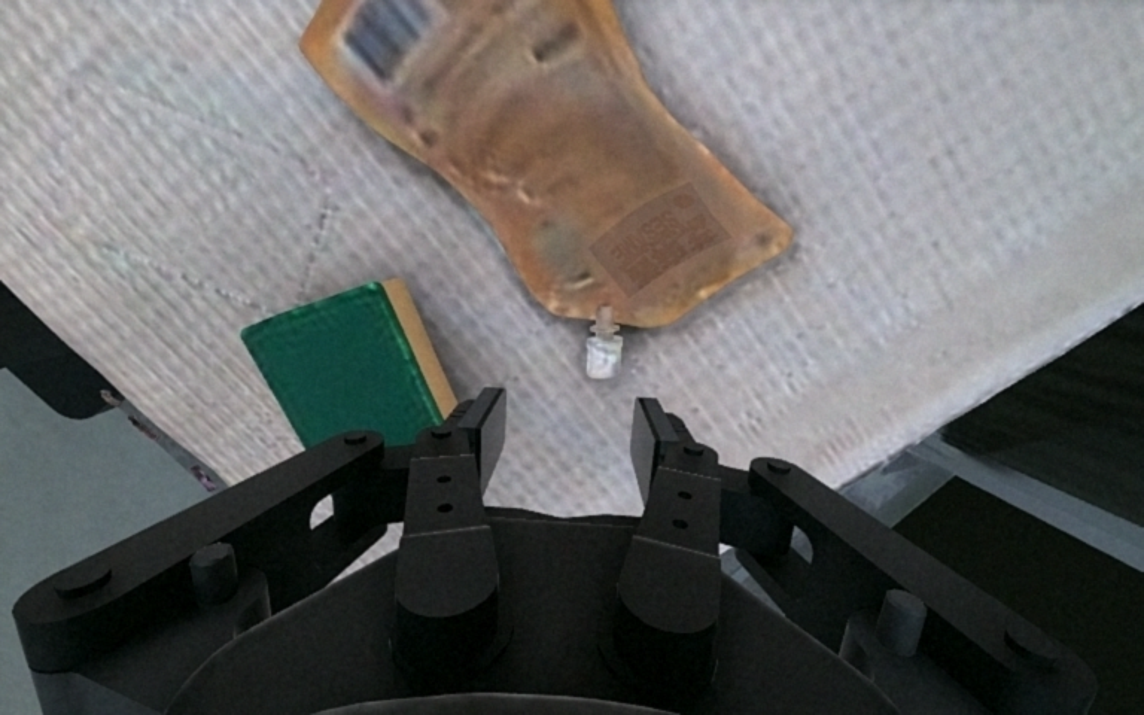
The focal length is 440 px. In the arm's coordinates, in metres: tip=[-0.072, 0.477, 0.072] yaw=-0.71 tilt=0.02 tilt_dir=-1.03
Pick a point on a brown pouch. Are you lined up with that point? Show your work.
Brown pouch: pixel (598, 203)
Spot straight below the gripper: (569, 360)
Error right in the image ~ 0.008 m
Error up in the image ~ 0.075 m
Image right, in the arm's axes = (cos(yaw), sin(yaw)) = (cos(-0.71), sin(-0.71)) = (0.758, -0.652)
Image up, in the arm's axes = (-sin(yaw), cos(yaw)) = (0.652, 0.758)
Move = error right * image right + error up * image up = 0.008 * (0.758, -0.652) + 0.075 * (0.652, 0.758) = (0.055, 0.052) m
New position = tip + move = (-0.072, 0.477) + (0.055, 0.052) = (-0.017, 0.529) m
Length of the move = sqrt(0.055**2 + 0.052**2) = 0.076 m
Lined up (within 0.02 m)? 0.076 >= 0.02, so no
